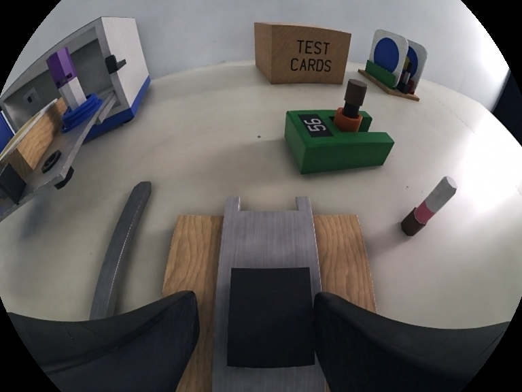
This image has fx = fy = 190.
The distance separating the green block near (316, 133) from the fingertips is 13 cm.
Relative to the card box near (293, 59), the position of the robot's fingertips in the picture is lower.
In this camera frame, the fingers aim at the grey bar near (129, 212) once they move up.
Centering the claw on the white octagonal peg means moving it 21 cm left and 16 cm up.
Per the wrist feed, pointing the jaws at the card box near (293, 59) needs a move up.
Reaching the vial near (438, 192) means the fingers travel 12 cm right, 5 cm up and 2 cm forward.
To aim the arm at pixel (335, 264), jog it 4 cm right and 1 cm up.
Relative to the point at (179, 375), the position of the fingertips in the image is higher.
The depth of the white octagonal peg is 12 cm.
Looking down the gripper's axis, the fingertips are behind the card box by 18 cm.
